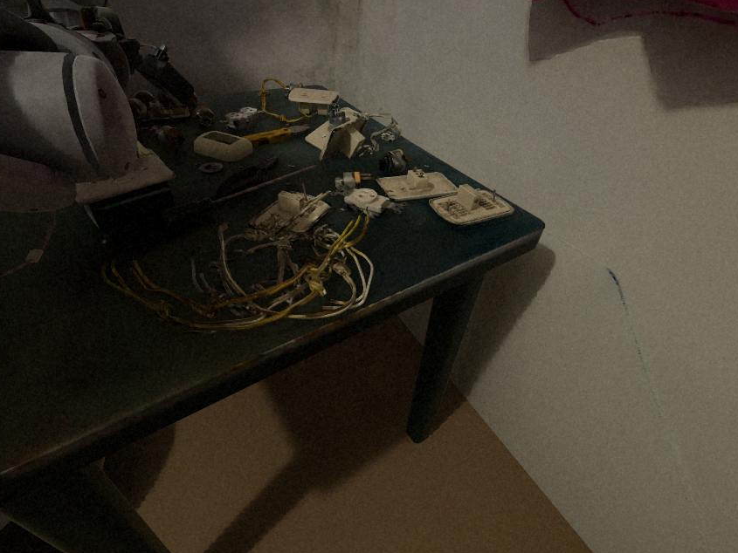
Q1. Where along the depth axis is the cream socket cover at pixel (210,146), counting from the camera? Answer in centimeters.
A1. I'd estimate 66.2 cm.

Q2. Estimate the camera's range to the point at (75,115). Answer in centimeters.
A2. It's about 22.0 cm away.

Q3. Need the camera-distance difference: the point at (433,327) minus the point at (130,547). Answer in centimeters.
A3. Roughly 24.6 cm farther from the camera.

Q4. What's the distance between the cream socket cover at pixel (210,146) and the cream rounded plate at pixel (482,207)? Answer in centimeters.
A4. Straight line: 46.9 cm.

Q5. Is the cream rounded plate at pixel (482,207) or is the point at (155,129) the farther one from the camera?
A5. The farther one is the point at (155,129).

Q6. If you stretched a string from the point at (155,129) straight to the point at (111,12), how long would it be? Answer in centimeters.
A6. About 35.2 cm.

